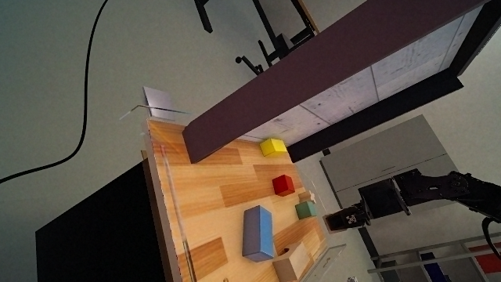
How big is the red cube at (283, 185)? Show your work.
Real size ≈ 3.6 cm
Edge pixels: (274, 188), (292, 183)
Size in pixels = √((292 − 274)² + (188 − 183)²) = 19 px
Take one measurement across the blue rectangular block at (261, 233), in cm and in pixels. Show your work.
Real size ≈ 3.9 cm
Edge pixels: (242, 233), (272, 233)
Size in pixels = 272 − 242 = 30 px
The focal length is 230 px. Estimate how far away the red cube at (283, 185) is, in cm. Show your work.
Depth = focal length × real size ÷ size in pixels = 230 × 3.6 ÷ 19 = 43.6 cm
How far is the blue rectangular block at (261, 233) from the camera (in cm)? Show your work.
Depth = focal length × real size ÷ size in pixels = 230 × 3.9 ÷ 30 = 29.9 cm
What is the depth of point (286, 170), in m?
0.512
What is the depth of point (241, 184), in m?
0.345
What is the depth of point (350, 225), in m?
0.329
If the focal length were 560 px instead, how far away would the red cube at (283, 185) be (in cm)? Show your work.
Depth = focal length × real size ÷ size in pixels = 560 × 3.6 ÷ 19 = 106.1 cm
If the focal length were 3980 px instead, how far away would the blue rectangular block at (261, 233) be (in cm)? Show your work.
Depth = focal length × real size ÷ size in pixels = 3980 × 3.9 ÷ 30 = 517.4 cm
